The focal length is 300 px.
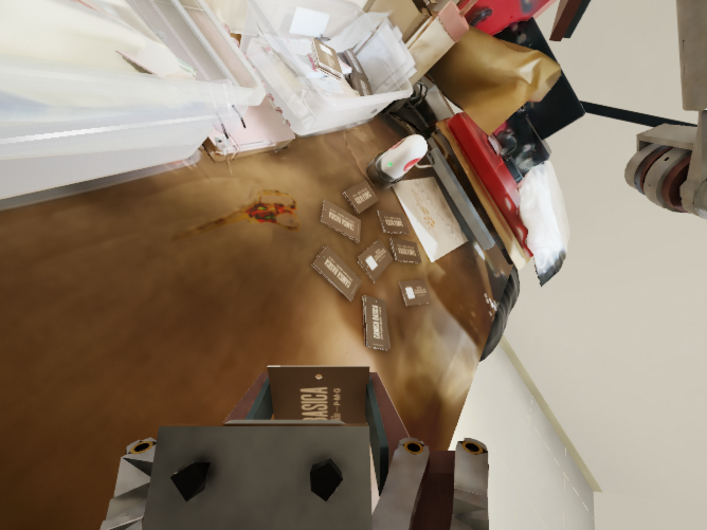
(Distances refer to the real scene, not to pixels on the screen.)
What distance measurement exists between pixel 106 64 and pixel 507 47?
31.98 inches

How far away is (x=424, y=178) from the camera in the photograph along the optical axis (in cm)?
84.6

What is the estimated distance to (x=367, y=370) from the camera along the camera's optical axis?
143mm

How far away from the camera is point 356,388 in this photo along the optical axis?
0.148m

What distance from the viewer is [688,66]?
29.1cm

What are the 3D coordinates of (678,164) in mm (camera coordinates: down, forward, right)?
(-110, 353, 355)

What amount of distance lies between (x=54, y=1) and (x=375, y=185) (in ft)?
1.697

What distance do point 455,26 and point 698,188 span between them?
56.7cm

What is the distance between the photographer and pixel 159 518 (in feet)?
0.105

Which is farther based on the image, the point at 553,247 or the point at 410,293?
the point at 553,247

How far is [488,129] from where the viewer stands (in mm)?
726

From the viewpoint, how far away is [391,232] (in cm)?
63.4

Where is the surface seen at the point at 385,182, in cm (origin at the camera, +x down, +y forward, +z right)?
(-17.6, 64.7, 6.6)

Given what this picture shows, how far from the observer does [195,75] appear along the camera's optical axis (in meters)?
0.327

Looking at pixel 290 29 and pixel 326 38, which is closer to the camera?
pixel 290 29

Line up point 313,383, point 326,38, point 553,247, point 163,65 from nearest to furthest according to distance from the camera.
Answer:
1. point 313,383
2. point 163,65
3. point 326,38
4. point 553,247

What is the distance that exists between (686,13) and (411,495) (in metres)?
0.429
